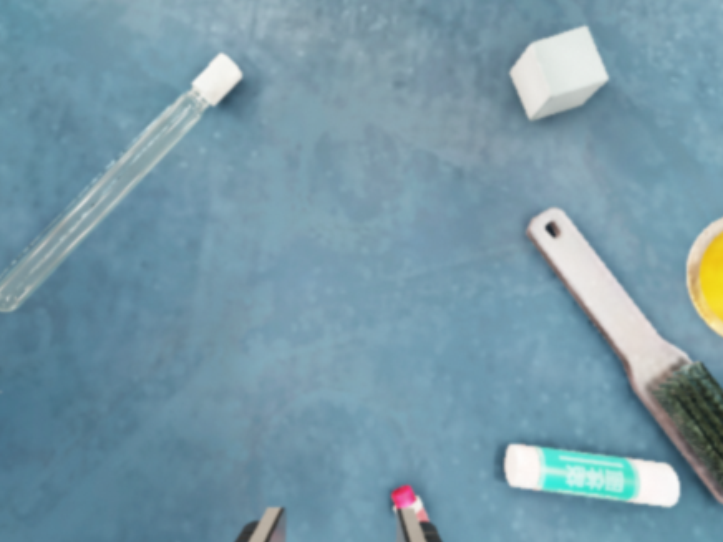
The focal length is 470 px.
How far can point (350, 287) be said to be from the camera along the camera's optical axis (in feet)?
0.994

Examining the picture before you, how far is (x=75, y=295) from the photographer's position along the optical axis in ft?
0.980

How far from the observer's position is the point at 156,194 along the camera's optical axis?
0.308 meters

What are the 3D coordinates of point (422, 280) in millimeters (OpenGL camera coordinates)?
(38, -7, -304)

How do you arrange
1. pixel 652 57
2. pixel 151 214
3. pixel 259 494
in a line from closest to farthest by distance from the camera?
pixel 259 494
pixel 151 214
pixel 652 57

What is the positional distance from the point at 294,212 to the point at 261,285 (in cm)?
5.2

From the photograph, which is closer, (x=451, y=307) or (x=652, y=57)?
(x=451, y=307)

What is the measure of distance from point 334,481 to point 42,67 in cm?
33.5

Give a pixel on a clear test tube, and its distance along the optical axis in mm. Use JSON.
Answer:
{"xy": [106, 196], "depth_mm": 291}

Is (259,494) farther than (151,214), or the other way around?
(151,214)

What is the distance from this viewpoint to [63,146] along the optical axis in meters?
0.311

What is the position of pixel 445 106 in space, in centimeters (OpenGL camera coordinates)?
(5.5, 11.0, -31.9)

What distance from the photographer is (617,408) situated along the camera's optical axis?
0.974ft

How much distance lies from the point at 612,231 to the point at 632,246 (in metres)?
0.016

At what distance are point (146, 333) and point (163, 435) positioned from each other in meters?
0.064

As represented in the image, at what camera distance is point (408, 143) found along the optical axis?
31.6 centimetres

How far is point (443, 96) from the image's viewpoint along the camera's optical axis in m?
0.320

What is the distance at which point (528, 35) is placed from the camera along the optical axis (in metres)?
0.327

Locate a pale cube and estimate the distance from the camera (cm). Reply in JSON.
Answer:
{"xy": [567, 63], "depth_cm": 28.7}
